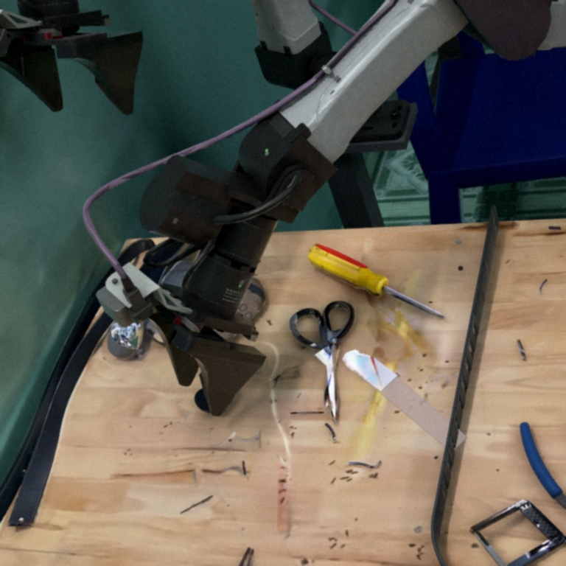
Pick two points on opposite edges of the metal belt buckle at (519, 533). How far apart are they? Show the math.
Real span ~ 5.9 cm
Opposite edges: (488, 552), (546, 517)
Span in pixels = sqrt((546 - 488)**2 + (552 - 517)**2) = 68 px
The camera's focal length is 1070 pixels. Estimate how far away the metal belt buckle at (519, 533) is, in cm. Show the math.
Distance = focal length * real span / span in pixels = 1070 * 5.9 / 68 = 92.8 cm
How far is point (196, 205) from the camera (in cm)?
97.0
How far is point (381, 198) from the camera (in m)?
2.152
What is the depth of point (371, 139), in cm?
134.4
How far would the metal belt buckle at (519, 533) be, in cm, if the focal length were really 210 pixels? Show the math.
Distance = focal length * real span / span in pixels = 210 * 5.9 / 68 = 18.2 cm
